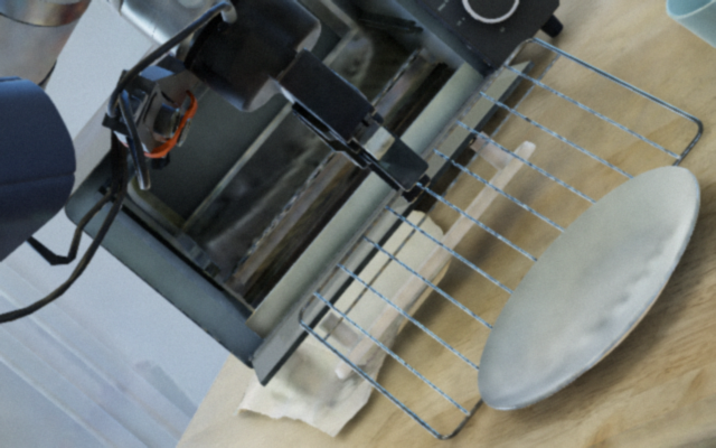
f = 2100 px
(1) Work out how far the surface at x=586, y=436 is from the camera's viewpoint. Answer in m.
Solution: 1.08 m
(2) Does the surface at x=552, y=262 fall at a range of less than 0.7 m from the camera?
Solution: no
(3) What's nearer the camera in this picture, the wire oven rack seen at x=323, y=339 or the surface at x=138, y=438?
Solution: the wire oven rack seen at x=323, y=339
(4) Work out whether the surface at x=642, y=254 or the surface at x=101, y=99 is the more distant one.
Solution: the surface at x=101, y=99
(5) Next: depth of the surface at x=552, y=68 minus depth of the white plate seen at x=603, y=290. Answer in m.
Solution: 0.38 m
